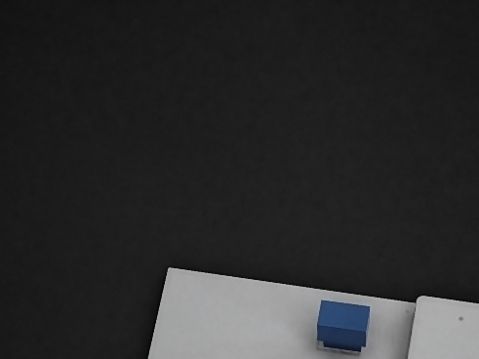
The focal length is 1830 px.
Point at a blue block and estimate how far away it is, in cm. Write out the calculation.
Position in the image: (342, 322)
Edge pixels: (317, 322), (368, 329)
Span in the image = sqrt((368 - 317)^2 + (329 - 322)^2) = 51 px
True span ≈ 2.3 cm
Depth = focal length * true span / span in the image = 1830 * 2.3 / 51 = 82.5 cm
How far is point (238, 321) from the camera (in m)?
0.806
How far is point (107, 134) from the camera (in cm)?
85.4
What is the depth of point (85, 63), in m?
0.871
